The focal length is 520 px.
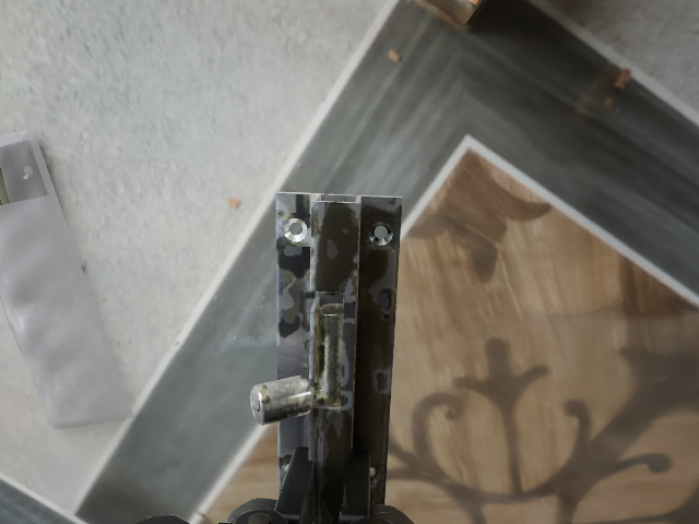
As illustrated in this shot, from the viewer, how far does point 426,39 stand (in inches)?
7.34

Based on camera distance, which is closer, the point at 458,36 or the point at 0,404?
the point at 458,36

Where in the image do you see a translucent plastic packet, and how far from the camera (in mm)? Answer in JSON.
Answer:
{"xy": [58, 307], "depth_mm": 212}

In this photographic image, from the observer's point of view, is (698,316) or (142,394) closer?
(698,316)

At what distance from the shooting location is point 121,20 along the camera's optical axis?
193 millimetres

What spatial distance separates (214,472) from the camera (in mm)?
240

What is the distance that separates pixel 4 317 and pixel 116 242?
0.064 metres

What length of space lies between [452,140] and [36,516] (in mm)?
262

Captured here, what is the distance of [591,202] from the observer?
7.73 inches

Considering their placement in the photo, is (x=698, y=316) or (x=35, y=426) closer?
(x=698, y=316)

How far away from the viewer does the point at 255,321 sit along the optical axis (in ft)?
0.720

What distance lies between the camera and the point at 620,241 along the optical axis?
199 millimetres

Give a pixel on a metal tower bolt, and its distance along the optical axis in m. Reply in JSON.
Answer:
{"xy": [347, 350], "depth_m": 0.137}

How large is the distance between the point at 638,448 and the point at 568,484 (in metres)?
0.033

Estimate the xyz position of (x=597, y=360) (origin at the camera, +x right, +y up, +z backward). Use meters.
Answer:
(0.101, -0.040, -0.212)

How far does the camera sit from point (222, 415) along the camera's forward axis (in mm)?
232

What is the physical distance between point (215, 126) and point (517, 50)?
0.113 meters

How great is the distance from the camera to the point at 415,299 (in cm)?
21.1

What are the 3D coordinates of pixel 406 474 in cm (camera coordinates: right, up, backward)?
(2.5, -9.4, -23.3)
